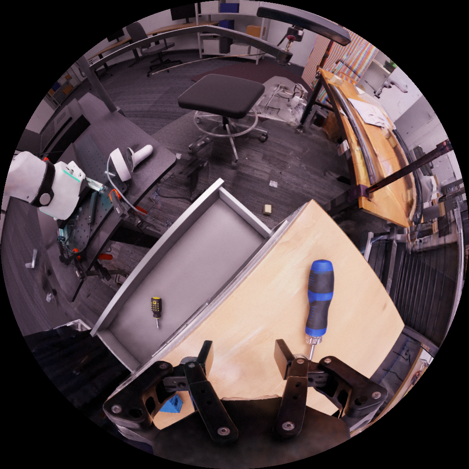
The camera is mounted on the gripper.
Input: Is 220 mm more than the distance from the fingertips to the blue grey screwdriver near x=317, y=300?
Output: yes
Input: Say whether the screwdriver near x=155, y=304 is left of the gripper.
Output: yes
Input: Give the two-axis move, ignoring depth, that centers the gripper on the surface at x=251, y=383. Give it in millimeters.
Output: 21 mm to the right; 139 mm down
Input: Which way is the surface at x=247, y=345 from the gripper, left or right?
Output: right
Input: The surface at x=155, y=285: nearer than 300 mm to the end effector's fingertips?
Output: no
